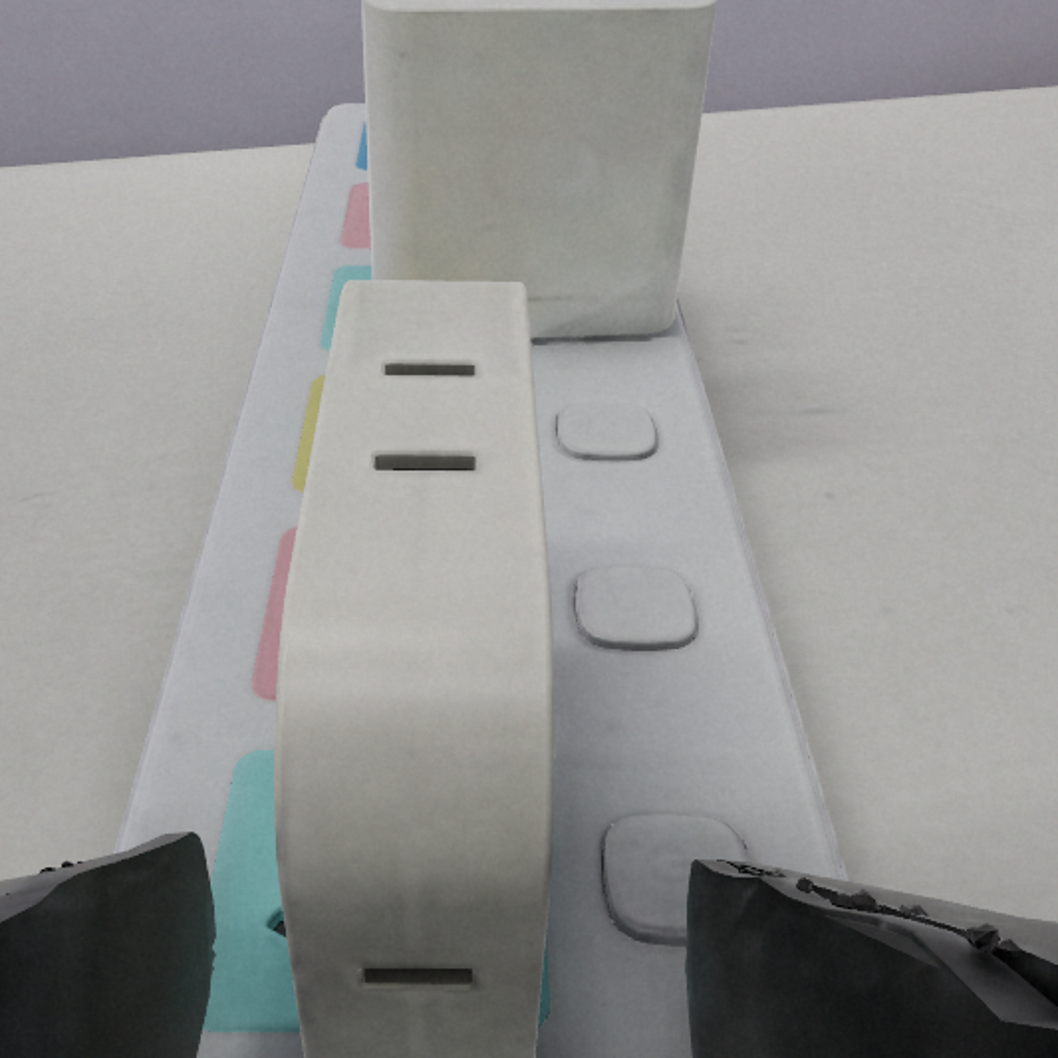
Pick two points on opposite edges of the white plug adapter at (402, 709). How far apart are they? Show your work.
Physical span ≈ 1.6 cm
Endpoints: (276, 709), (553, 709)
Span in pixels = 553 - 276 = 277 px
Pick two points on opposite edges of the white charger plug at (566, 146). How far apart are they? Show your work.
Physical span ≈ 5.3 cm
Endpoints: (367, 146), (698, 146)
Span in pixels = 698 - 367 = 331 px
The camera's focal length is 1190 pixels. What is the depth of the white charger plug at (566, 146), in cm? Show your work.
Distance from the camera = focal length · physical span / span in pixels = 1190 · 5.3 / 331 = 19.1 cm
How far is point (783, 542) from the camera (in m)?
0.217
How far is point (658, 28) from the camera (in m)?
0.179
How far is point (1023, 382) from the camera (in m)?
0.262
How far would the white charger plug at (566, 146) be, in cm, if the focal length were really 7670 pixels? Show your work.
Distance from the camera = focal length · physical span / span in pixels = 7670 · 5.3 / 331 = 122.8 cm
